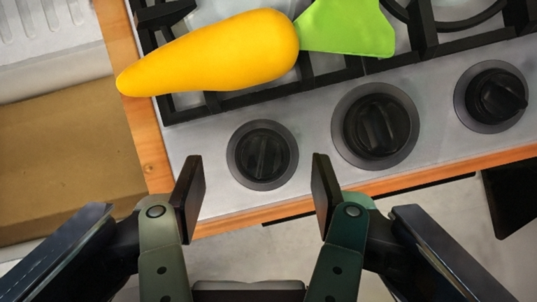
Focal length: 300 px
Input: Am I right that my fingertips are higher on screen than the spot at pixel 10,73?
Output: Nope
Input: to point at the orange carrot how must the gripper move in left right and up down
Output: Left: 0.007 metres, then up: 0.044 metres
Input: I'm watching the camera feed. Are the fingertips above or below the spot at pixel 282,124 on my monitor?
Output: Below
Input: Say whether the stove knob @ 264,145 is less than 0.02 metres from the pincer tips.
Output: Nope
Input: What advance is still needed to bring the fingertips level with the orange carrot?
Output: 0.037 metres
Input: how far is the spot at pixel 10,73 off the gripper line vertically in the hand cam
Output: Up: 0.016 metres
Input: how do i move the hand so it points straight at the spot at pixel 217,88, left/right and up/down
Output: Left: 0.024 metres, then up: 0.028 metres
